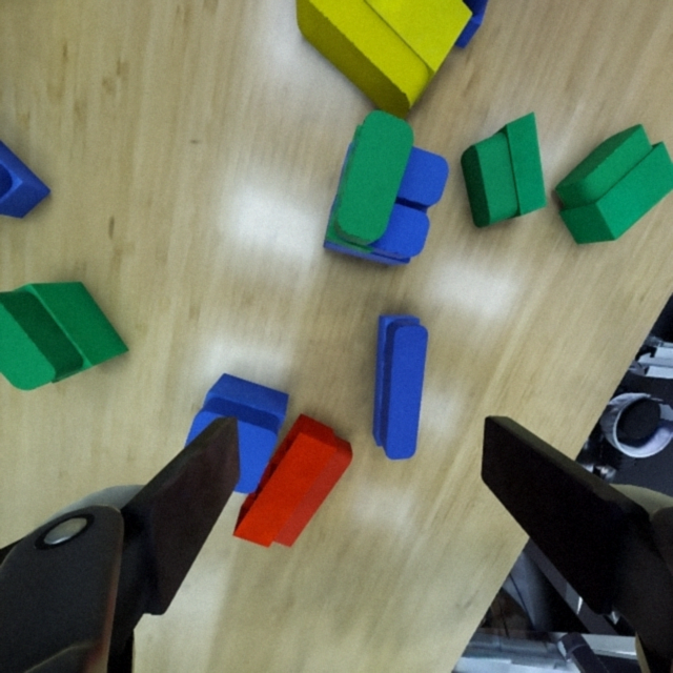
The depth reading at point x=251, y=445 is 0.181 meters.
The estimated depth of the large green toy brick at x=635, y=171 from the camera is 0.190 meters.
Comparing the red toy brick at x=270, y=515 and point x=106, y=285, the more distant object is the red toy brick at x=270, y=515.
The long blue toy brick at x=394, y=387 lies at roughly 0.204 meters from the camera.
